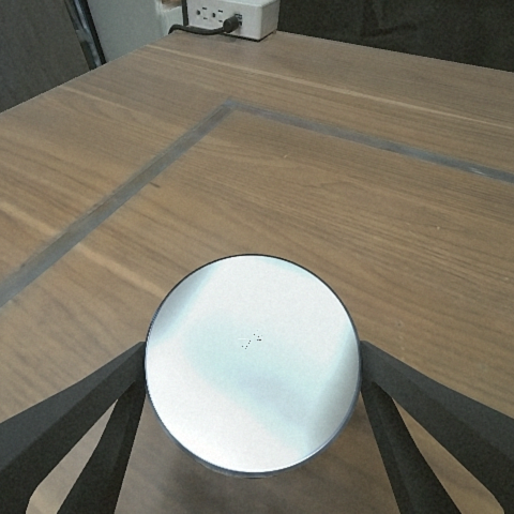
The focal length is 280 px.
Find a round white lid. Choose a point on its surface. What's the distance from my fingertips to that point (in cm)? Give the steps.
Where the fingertips would meet: at (251, 353), depth ≈ 11.2 cm
Round white lid: at (270, 343), depth ≈ 10.6 cm
Forward = object depth − fingertip depth = 10.6 − 11.2 = -0.6 cm
Right of the fingertips ≈ 0.7 cm
Down from the fingertips ≈ -0.6 cm
Distance = √(forward² + right² + down²) = √((-0.6)² + 0.7² + (-0.6)²) = 1.1 cm
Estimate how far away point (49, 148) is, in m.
0.278
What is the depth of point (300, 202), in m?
0.232
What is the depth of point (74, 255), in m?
0.200
